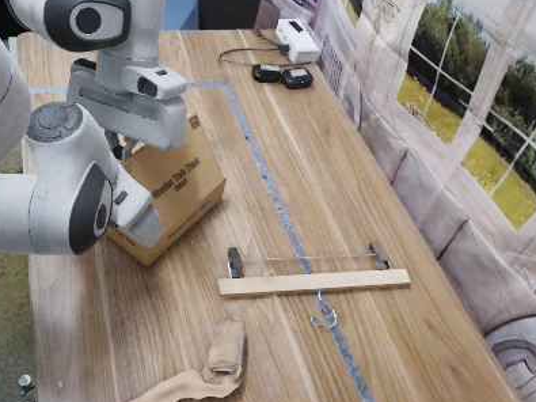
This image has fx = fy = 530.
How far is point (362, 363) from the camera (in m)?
0.85
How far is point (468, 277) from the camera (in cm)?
96.8
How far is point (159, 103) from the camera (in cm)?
72.7
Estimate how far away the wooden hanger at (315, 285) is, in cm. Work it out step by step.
True size ~ 35.2 cm
Edges: (218, 290), (409, 282)
Size in the image = sqrt((409 - 218)**2 + (290 - 282)**2) = 191 px
Depth = focal length * true size / size in the image = 530 * 35.2 / 191 = 97.7 cm
